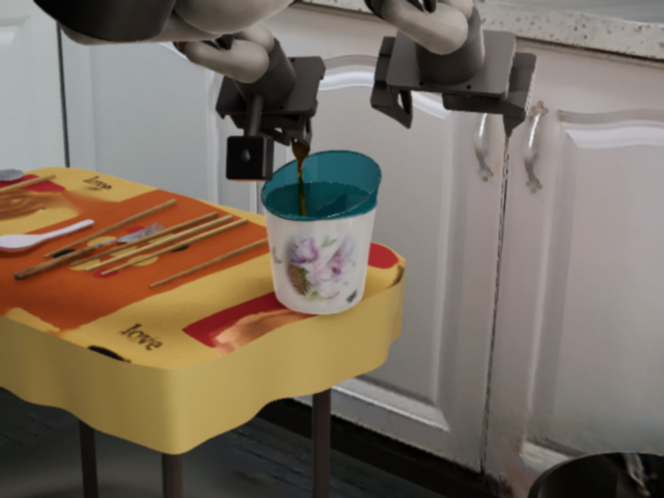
Roughly how far is the wooden chopstick located at x=156, y=244 from the white floral container located at x=303, y=280 in the actual scene in centimeters? Number only.

26

Estimate the camera's range to the wooden chopstick located at x=156, y=244. (in centimeters) Number only.

147

Give the depth of the white floral container located at x=303, y=280 relative to the camera. (in centimeters) Number only.

128

what is distance of the spot at x=470, y=356 to the camera
(in centimeters) Number only.

177

